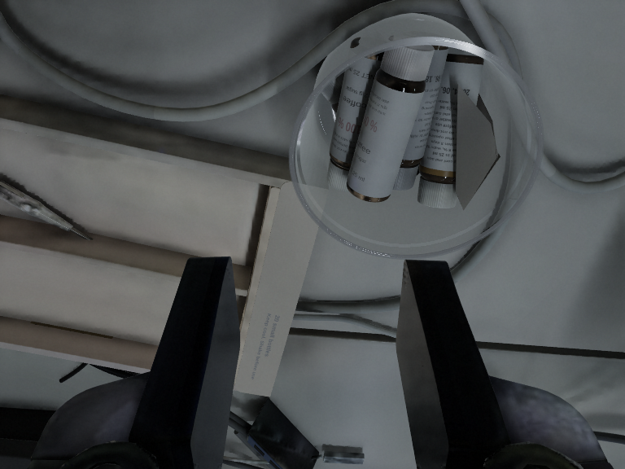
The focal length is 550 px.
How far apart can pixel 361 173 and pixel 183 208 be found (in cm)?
14.3

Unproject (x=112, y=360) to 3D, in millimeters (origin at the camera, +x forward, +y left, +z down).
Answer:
(403, 146, 92)

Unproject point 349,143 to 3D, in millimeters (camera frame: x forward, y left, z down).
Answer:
(282, -19, -46)

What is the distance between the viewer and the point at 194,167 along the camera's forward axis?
12.50 inches

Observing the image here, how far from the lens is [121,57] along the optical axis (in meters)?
0.308

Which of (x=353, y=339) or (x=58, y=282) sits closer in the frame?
(x=58, y=282)

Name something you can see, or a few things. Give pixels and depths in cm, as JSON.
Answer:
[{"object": "small bottle", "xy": [383, 142], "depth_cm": 25.8}, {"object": "small black hub", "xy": [281, 432], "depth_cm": 50.7}]

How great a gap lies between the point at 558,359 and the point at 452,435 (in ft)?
1.432

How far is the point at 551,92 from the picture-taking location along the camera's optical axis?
31.1cm

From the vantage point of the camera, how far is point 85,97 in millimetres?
301

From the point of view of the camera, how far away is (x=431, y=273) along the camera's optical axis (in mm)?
90

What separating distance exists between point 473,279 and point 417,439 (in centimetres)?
33.3

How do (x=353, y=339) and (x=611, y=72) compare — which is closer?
(x=611, y=72)

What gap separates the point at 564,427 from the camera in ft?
0.224

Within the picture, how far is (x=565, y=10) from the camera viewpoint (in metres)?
0.284

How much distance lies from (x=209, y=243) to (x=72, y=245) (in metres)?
0.088

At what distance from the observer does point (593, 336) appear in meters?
0.433

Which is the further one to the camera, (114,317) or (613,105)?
(114,317)
